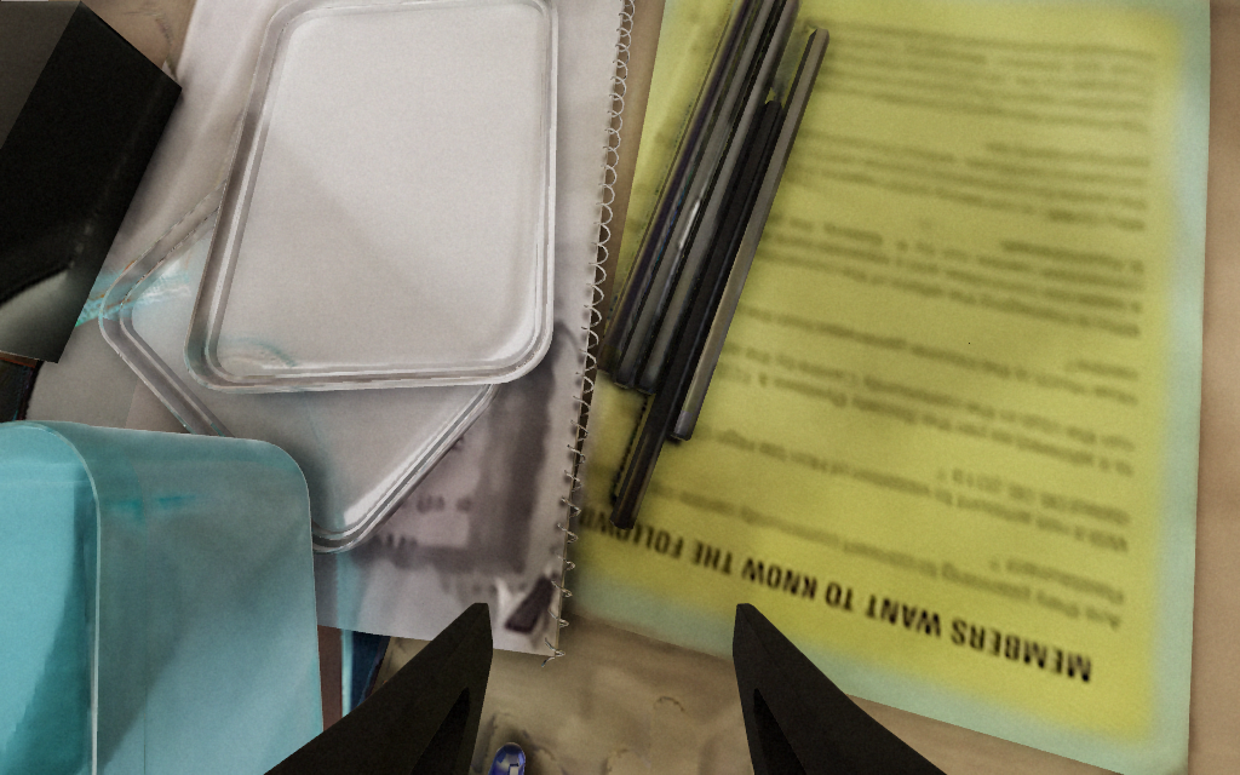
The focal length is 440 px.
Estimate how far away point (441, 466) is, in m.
0.151
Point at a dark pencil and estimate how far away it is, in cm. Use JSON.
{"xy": [626, 518], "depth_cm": 14.3}
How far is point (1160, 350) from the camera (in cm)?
14.7
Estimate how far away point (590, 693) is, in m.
0.142
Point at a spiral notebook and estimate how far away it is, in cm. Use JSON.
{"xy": [443, 529], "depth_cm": 14.6}
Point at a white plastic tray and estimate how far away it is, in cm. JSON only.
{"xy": [361, 242], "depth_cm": 16.5}
